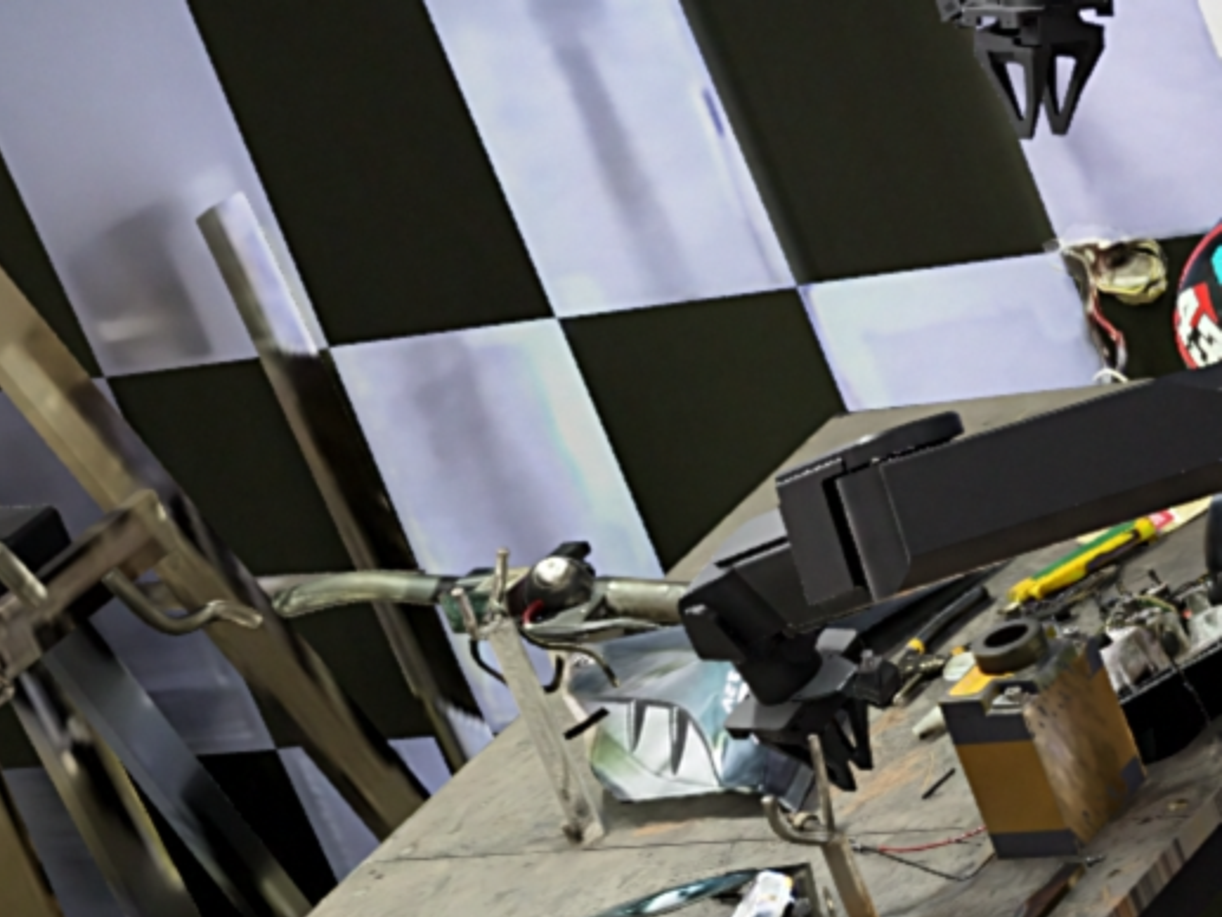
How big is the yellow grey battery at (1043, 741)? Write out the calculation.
Real size ≈ 13.8 cm
Edges: (1016, 671), (1084, 848)
Size in the image = sqrt((1084 - 1016)^2 + (848 - 671)^2) = 190 px
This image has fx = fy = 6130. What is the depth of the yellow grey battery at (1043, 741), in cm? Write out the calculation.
Depth = focal length * real size / size in the image = 6130 * 13.8 / 190 = 445.2 cm
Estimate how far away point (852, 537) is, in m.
4.082
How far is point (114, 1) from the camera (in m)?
6.126
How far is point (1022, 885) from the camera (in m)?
4.393
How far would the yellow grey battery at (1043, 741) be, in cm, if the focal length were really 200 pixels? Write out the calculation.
Depth = focal length * real size / size in the image = 200 * 13.8 / 190 = 14.5 cm
